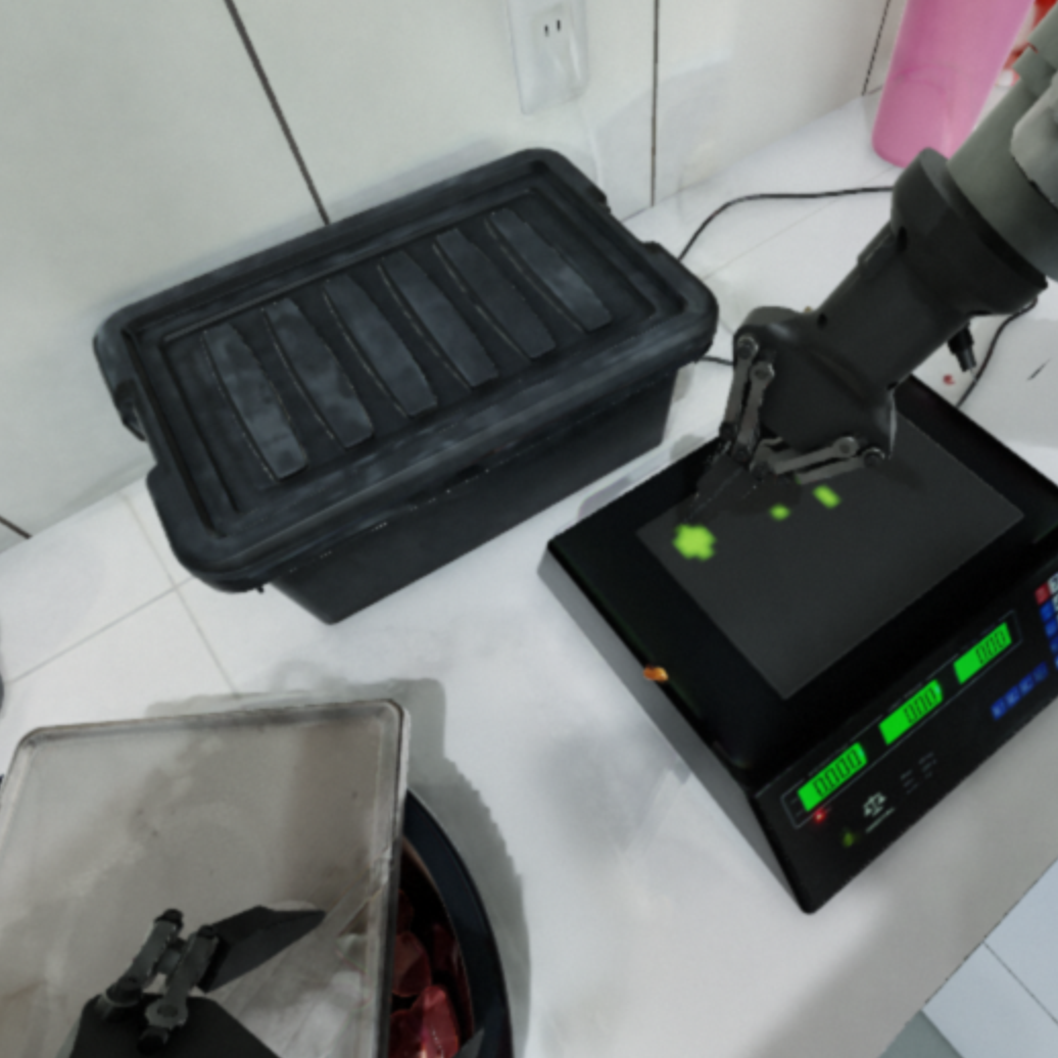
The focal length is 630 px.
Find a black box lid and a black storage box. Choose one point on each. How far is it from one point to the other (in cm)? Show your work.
Black box lid: at (405, 315), depth ≈ 48.6 cm
Black storage box: at (556, 458), depth ≈ 51.3 cm
Offset in the image plane ≈ 15.5 cm
Depth offset = 51.3 - 48.6 = 2.7 cm
Straight-line distance = √(offset in the image plane² + depth offset²) = √(15.5² + 2.7²) = 15.7 cm
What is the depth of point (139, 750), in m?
0.359
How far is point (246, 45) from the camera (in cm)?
43.4
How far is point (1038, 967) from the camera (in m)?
1.174
